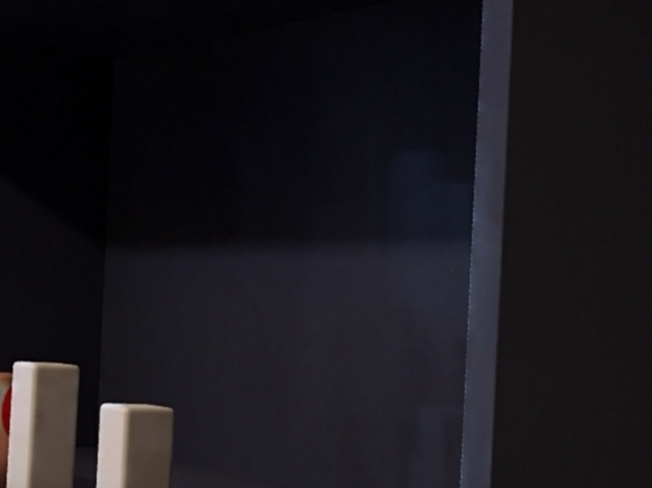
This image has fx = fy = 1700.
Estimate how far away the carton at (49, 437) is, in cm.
120.3
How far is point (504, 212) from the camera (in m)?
0.66
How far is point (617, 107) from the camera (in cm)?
69.2
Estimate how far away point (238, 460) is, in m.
1.46
